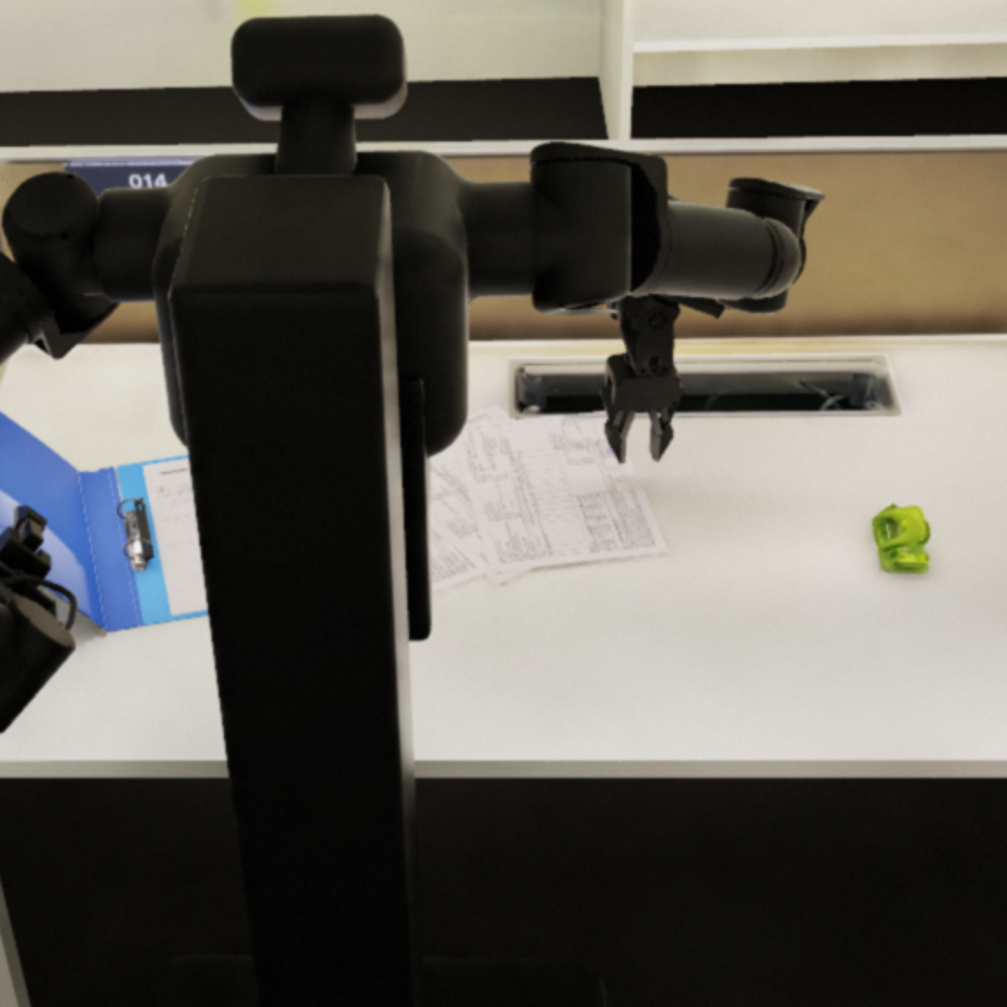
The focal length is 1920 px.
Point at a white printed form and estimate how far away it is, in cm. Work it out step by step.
Location: (521, 511)
Endpoints: (470, 499), (639, 480)
Size in pixels = √((639 − 470)² + (499 − 480)²) = 170 px
True size ≈ 21.1 cm
Depth = focal length × true size / size in pixels = 1920 × 21.1 / 170 = 238.3 cm
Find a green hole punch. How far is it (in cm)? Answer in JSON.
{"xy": [902, 534], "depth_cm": 221.3}
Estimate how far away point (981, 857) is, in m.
2.832
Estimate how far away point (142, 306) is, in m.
2.626
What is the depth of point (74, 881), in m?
2.845
